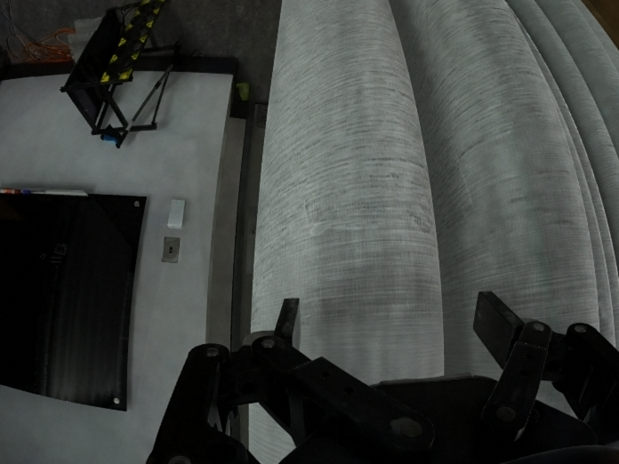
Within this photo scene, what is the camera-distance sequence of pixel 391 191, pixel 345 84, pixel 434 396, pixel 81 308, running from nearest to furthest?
pixel 434 396, pixel 391 191, pixel 345 84, pixel 81 308

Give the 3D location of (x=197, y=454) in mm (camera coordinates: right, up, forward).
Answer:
(-25, -50, 62)

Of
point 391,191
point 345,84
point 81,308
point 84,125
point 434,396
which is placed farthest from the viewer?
point 84,125

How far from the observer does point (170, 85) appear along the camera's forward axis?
1.649 m

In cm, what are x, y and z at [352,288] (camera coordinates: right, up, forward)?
(2.2, -2.8, 16.8)

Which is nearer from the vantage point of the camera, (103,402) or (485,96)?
(485,96)

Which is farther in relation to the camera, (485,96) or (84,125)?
(84,125)

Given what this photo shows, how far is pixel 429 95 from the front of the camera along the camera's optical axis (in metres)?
0.272

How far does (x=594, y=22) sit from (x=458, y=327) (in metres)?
0.913

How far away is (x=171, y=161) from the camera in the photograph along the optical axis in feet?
4.873

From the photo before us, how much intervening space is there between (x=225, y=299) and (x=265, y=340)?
1664 millimetres

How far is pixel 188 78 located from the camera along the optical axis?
168.9cm

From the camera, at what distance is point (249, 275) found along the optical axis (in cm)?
177.6

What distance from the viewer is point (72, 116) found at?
1.459 m

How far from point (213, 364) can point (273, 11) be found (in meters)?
1.864

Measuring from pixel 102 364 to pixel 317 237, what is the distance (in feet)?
4.282

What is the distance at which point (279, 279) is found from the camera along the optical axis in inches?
8.03

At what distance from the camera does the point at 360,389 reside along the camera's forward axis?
0.079 m

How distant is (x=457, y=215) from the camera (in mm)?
226

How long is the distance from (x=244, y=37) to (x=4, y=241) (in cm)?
162.9

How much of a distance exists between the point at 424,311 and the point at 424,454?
4.25 inches

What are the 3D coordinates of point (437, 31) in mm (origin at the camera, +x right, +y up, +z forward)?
(110, 174, 246)

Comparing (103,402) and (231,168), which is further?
(231,168)
